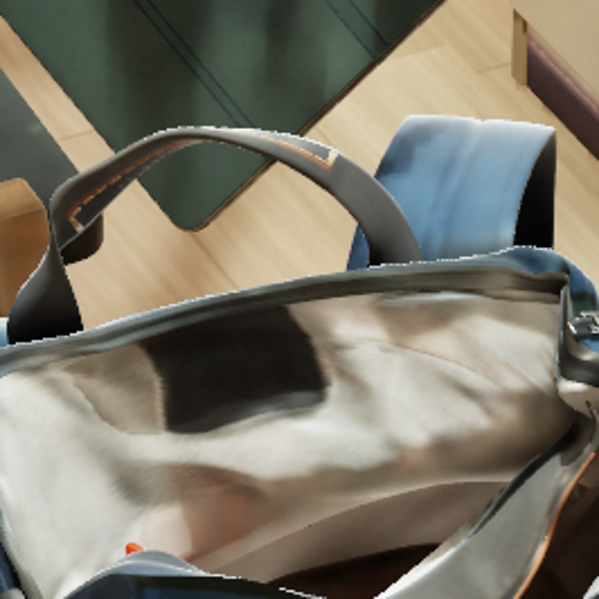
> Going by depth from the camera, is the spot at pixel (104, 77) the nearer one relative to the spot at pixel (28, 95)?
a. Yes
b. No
a.
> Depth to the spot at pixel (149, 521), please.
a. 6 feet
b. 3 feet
a.
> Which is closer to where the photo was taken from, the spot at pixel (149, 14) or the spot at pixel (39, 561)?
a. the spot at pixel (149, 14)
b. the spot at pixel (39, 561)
b.
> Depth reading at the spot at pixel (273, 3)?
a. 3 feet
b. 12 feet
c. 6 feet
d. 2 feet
c.
